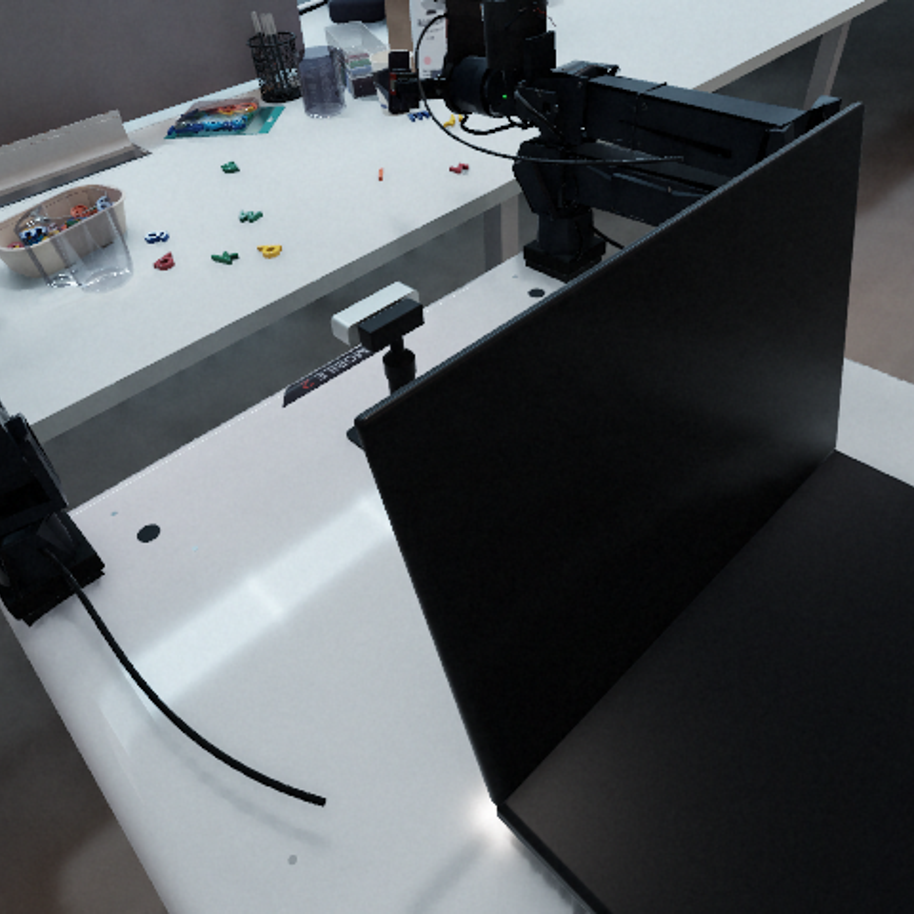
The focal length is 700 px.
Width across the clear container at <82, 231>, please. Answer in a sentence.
To fit around the clear container at <82, 231>, the fingers should spread 106 millimetres.

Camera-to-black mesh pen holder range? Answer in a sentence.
Relative to the camera, the black mesh pen holder sits at a depth of 1311 millimetres.

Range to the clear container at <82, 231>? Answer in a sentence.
From the look of it, the clear container at <82, 231> is 794 millimetres from the camera.

